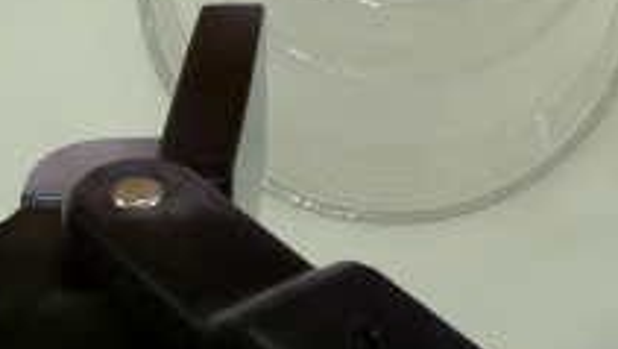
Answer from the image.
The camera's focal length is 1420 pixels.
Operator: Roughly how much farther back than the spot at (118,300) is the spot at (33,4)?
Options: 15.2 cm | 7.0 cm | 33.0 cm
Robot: 15.2 cm
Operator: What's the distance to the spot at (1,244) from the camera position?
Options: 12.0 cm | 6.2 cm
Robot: 12.0 cm
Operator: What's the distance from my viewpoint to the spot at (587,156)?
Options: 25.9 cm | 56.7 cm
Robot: 25.9 cm
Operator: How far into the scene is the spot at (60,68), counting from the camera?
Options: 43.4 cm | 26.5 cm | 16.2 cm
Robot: 26.5 cm
